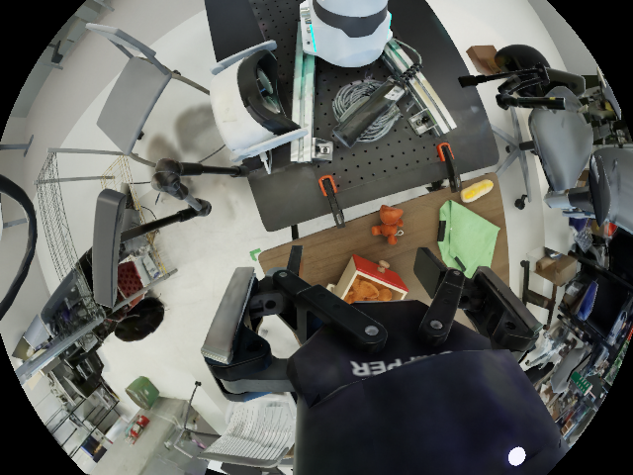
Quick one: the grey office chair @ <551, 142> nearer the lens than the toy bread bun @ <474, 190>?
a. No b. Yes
a

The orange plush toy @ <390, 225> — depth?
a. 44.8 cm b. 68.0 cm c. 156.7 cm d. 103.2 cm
a

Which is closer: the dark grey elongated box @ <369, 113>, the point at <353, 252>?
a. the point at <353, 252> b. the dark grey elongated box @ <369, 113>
b

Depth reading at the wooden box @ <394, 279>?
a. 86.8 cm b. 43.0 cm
b

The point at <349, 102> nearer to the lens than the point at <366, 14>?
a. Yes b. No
b

